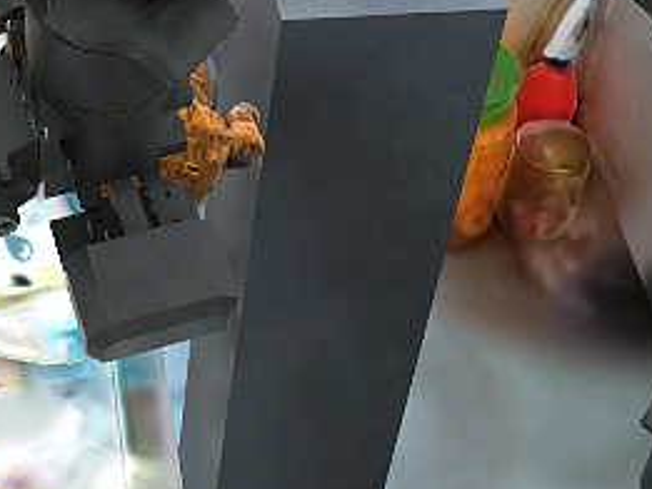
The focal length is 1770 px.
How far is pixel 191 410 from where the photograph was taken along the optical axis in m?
1.51

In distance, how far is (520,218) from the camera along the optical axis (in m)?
1.84

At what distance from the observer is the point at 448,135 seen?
1.15 meters

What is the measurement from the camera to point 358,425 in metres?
1.38

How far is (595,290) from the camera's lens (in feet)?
5.99

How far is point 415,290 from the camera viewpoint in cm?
126.7

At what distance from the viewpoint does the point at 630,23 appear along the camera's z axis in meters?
1.81

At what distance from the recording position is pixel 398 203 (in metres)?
1.19

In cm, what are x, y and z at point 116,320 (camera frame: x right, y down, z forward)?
(-7.9, 2.9, 66.8)

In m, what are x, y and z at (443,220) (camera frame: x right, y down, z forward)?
(0.079, -0.016, 1.215)

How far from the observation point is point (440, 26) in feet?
3.53

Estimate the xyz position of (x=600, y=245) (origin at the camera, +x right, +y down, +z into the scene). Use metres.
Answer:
(0.283, 0.001, 1.868)
